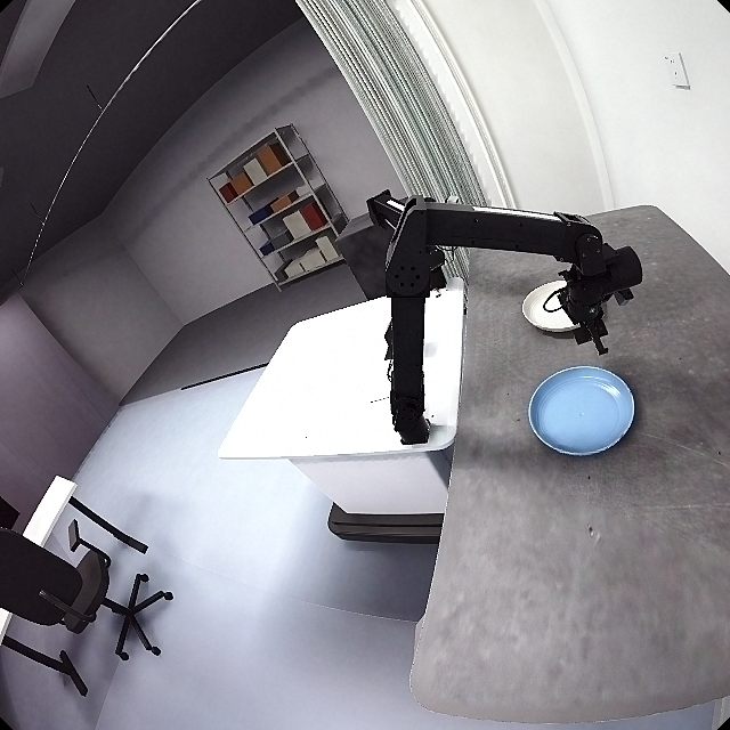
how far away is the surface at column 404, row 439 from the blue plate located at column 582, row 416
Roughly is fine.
The direct distance between the blue plate located at column 582, row 416 and the surface at column 404, row 439 works out to 34 cm.
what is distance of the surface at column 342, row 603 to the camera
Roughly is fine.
The distance from the camera to the surface at column 342, row 603 is 118 cm.
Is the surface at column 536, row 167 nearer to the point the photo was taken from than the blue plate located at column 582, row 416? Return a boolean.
False
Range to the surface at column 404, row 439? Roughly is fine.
The range from the camera to the surface at column 404, row 439 is 68 cm.
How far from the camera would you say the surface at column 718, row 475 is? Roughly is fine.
The surface at column 718, row 475 sits 32 cm from the camera.
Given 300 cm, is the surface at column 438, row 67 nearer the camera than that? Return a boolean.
True
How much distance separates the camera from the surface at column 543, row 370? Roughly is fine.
From where the picture was taken, the surface at column 543, row 370 is about 66 cm away.
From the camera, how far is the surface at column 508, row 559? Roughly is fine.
The depth of the surface at column 508, row 559 is 43 cm.
